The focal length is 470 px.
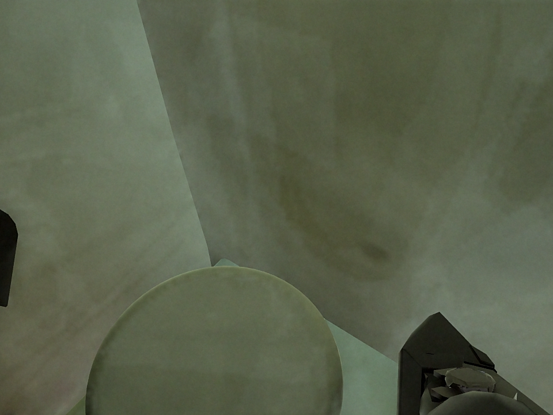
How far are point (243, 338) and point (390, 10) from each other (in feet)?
0.225

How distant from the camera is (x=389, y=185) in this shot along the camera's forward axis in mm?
112

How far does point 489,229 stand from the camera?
0.333 ft

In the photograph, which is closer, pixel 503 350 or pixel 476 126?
pixel 476 126

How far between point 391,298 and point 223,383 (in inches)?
2.72

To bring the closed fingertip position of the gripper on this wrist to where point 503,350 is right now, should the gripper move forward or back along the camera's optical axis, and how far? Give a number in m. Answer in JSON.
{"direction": "forward", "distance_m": 0.020}

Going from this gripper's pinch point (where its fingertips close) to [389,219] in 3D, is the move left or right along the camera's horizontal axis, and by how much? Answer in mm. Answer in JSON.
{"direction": "right", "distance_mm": 42}

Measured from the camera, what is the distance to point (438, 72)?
8.5 centimetres

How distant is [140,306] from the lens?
101 mm

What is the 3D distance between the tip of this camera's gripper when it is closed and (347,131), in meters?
0.057

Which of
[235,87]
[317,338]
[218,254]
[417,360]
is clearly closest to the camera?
[417,360]

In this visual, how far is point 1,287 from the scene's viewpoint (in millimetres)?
90

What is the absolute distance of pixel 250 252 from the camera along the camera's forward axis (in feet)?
0.591

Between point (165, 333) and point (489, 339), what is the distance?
0.283 ft

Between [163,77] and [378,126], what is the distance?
70 millimetres

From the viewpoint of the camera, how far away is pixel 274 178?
0.455 ft

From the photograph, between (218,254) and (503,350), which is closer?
(503,350)

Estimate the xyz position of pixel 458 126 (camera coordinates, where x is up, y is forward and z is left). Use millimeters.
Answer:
(16, 90, -35)

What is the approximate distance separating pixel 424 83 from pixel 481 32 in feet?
0.048

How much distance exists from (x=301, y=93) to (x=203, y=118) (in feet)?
0.138

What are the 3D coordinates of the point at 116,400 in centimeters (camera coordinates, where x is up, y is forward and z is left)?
(-3.6, 8.9, 3.0)

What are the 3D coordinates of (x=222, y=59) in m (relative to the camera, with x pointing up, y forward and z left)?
(0.037, 0.119, 0.014)

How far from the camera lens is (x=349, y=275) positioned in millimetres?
148

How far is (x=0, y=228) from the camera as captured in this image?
8.5cm

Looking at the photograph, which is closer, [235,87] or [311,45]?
[311,45]

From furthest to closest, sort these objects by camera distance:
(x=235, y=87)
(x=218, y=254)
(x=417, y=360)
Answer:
(x=218, y=254) → (x=235, y=87) → (x=417, y=360)

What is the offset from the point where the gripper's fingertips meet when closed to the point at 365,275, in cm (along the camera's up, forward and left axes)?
(1.0, 3.7, -4.0)
